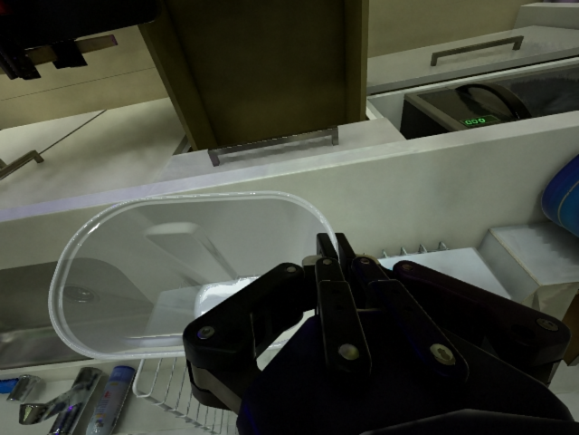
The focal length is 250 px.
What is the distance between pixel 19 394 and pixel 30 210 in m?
0.747

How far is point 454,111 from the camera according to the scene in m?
0.534

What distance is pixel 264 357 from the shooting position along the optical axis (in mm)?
557

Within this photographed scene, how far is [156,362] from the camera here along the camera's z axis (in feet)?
2.516

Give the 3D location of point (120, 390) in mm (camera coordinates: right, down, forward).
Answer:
(-482, 492, 727)

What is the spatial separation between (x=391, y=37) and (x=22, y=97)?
150.0 centimetres

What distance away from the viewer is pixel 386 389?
6.6 centimetres

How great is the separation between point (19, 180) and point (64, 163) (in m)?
0.096

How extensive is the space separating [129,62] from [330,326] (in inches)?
50.00

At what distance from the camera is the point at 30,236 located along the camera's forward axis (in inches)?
16.44

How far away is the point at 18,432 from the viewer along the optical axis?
0.735 metres

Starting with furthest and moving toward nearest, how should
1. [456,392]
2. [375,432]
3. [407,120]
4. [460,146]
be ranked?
[407,120]
[460,146]
[456,392]
[375,432]

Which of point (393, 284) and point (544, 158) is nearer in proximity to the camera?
point (393, 284)

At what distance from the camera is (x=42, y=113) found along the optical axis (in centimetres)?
109.1

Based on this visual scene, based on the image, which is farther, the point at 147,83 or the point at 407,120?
the point at 147,83

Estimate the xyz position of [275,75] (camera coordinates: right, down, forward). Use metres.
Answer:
(-0.034, -0.343, 0.617)

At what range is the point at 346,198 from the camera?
1.293ft
